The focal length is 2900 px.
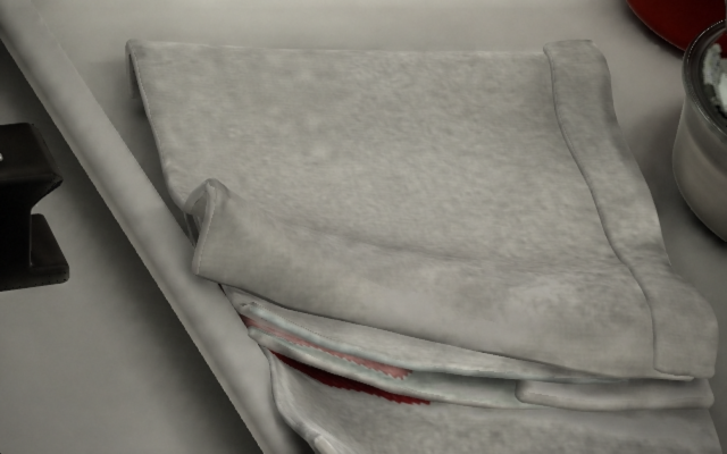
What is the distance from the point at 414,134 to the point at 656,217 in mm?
74

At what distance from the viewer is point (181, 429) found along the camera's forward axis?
29.85 inches

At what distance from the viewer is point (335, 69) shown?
0.85m

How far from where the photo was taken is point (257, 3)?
0.91m

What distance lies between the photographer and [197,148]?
0.81 meters

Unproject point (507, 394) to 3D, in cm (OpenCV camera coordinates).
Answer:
(3.8, 4.5, 77.6)

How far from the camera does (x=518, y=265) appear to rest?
79.6 centimetres

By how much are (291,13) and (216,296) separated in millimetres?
181

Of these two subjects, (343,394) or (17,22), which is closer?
(343,394)

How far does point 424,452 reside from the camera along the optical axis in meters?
0.76

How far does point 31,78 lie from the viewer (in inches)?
32.41

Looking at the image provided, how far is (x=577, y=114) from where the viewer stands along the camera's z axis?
855 mm

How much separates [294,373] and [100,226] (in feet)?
0.33

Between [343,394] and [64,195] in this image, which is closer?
[343,394]

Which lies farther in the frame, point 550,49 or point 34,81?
point 550,49

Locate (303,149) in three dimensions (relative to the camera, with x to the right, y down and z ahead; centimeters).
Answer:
(-1.7, -2.2, 82.0)

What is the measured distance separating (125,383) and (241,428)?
0.110 feet
